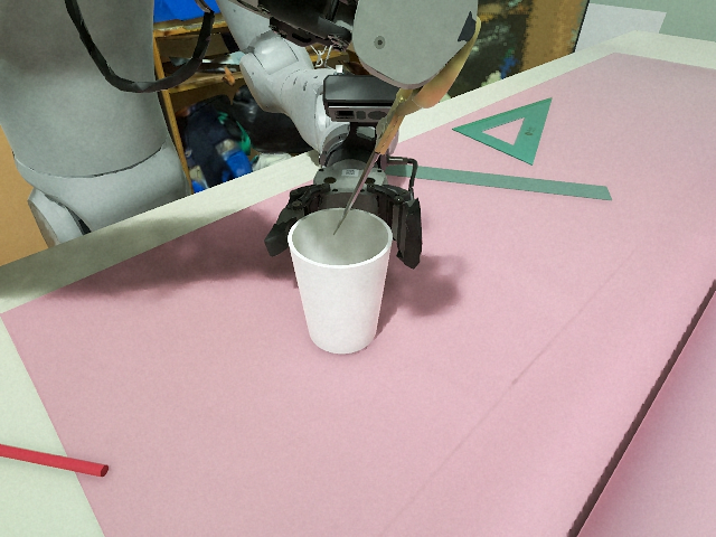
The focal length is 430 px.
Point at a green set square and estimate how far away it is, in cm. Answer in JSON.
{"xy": [529, 148], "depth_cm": 73.5}
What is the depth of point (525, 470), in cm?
31.3
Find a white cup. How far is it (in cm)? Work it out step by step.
Location: (335, 326)
Endpoints: (295, 272), (383, 287)
Apparent span = √((383 − 295)² + (287 − 272)²) = 89 px
True span ≈ 7.3 cm
Distance = focal length × true span ÷ apparent span = 430 × 7.3 ÷ 89 = 35.3 cm
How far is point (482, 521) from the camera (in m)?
0.287
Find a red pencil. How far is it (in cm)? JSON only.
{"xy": [79, 463], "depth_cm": 30.8}
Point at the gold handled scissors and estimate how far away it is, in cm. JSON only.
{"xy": [425, 96], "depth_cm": 19.9}
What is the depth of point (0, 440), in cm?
33.2
